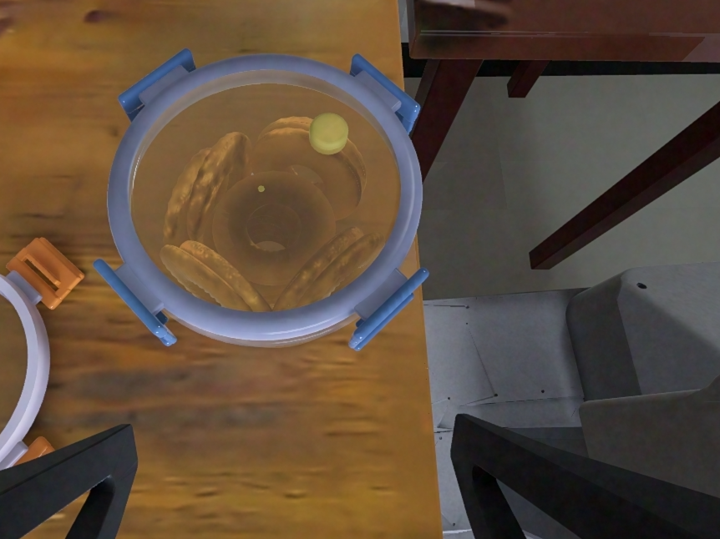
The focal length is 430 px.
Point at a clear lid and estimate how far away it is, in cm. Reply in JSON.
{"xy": [220, 173], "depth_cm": 16.4}
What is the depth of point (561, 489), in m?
0.072
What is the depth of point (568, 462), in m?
0.075
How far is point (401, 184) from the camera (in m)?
0.161
